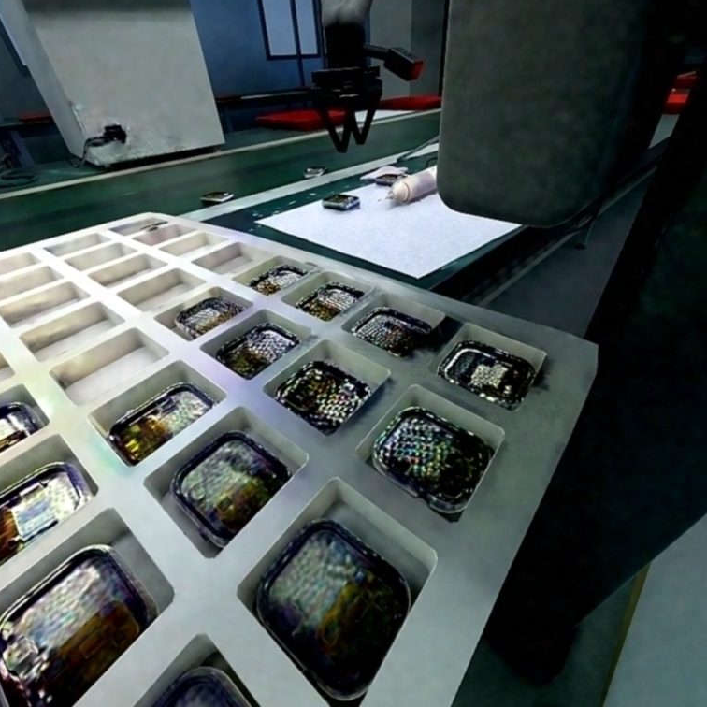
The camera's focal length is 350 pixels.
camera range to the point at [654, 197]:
7.4 in.
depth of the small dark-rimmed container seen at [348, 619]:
4.5 in.
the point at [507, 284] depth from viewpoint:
56.3 in.
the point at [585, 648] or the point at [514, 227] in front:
The point at [514, 227].
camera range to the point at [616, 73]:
6.0 in.
